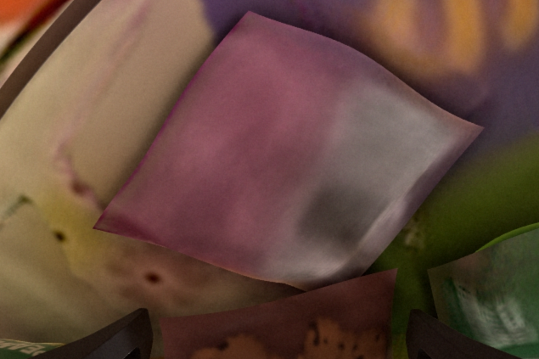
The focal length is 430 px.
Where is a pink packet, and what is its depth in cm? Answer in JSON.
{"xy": [281, 117], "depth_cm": 9.4}
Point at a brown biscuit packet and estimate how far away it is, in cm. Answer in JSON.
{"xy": [324, 351], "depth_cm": 12.0}
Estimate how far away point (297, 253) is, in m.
0.109
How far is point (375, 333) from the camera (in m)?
0.127
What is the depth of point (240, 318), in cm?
10.9
